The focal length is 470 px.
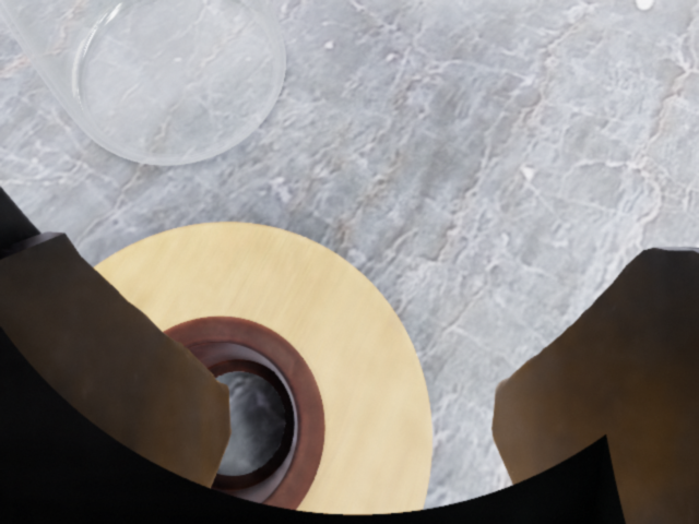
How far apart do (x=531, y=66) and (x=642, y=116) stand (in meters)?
0.048

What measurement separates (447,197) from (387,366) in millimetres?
75

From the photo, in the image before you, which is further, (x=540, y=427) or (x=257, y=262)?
(x=257, y=262)

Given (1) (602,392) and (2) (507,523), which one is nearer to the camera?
(2) (507,523)

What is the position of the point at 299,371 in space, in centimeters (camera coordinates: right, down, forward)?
(-1.4, 3.1, 13.0)

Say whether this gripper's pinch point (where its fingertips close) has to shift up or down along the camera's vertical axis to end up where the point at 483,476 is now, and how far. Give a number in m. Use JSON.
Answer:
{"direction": "down", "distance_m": 0.044}

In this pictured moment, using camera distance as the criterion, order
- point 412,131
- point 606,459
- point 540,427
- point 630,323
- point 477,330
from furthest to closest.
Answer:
point 412,131 > point 477,330 > point 540,427 > point 630,323 > point 606,459

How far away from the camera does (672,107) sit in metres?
0.186

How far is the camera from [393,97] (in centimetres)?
18.8

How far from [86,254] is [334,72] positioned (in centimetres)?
11.9

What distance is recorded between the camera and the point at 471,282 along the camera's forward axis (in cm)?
16.8

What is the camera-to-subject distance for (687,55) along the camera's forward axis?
193mm

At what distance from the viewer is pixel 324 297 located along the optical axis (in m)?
0.136

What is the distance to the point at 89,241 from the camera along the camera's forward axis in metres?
0.173

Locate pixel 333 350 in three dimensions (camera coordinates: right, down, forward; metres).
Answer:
(-0.004, 0.025, 0.132)

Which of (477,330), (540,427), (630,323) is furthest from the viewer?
(477,330)

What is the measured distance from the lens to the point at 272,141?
18.3cm

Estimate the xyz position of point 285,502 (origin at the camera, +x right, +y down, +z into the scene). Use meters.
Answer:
(-0.017, 0.063, 0.122)

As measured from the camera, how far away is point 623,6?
0.200 meters

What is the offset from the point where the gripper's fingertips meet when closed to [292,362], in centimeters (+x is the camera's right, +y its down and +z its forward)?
(-1.8, 0.3, 2.9)

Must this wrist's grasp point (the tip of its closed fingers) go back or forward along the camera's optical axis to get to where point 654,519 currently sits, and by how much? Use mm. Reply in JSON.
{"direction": "back", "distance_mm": 51}

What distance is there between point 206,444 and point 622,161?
177 mm

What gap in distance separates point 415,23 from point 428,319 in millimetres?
126

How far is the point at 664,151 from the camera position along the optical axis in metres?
0.181

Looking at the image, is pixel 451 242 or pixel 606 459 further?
pixel 451 242

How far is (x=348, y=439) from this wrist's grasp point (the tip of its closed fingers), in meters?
0.033
